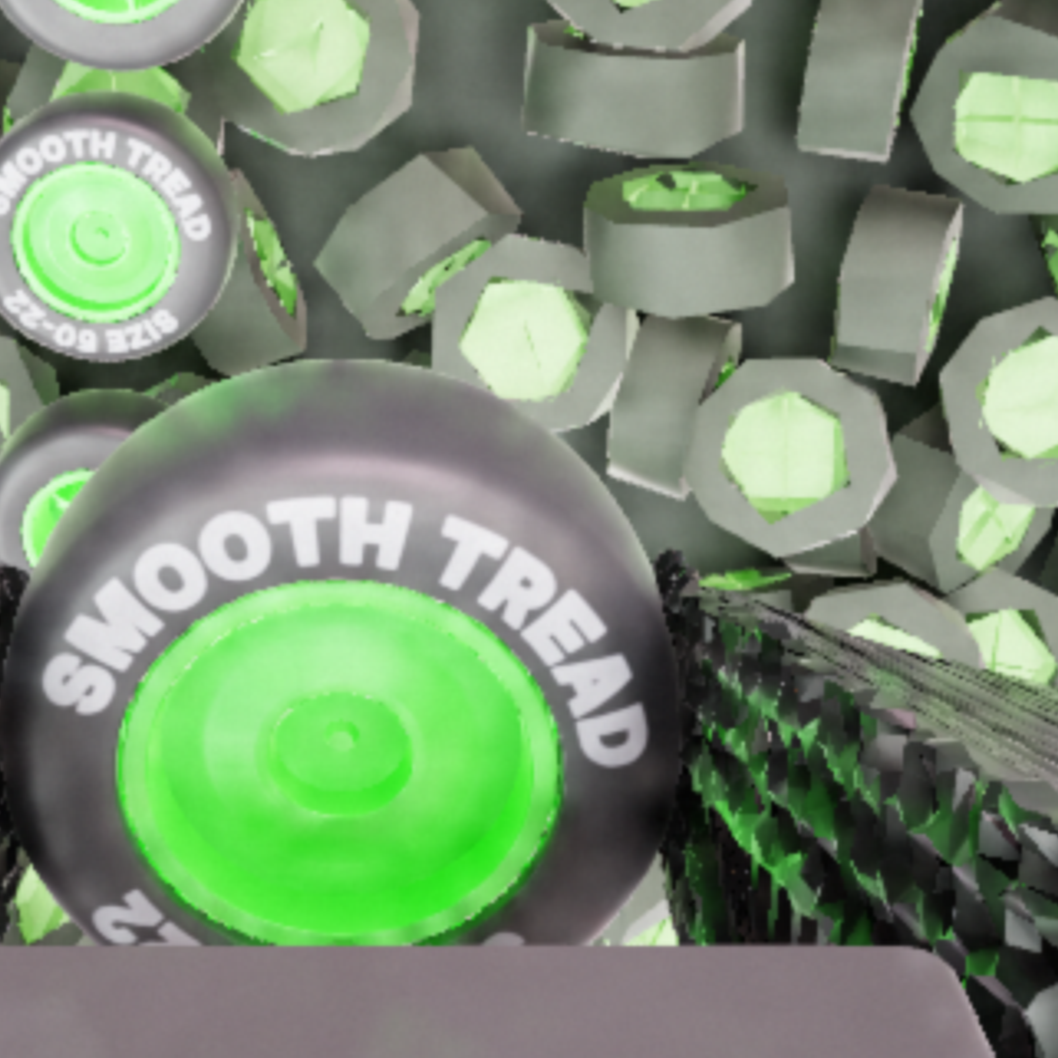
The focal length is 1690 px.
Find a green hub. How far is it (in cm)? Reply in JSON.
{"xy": [281, 733], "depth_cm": 12.5}
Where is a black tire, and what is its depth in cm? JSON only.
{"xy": [281, 453], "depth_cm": 11.3}
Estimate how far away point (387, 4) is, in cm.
36.4
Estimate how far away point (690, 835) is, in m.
0.119
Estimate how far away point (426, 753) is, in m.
0.122
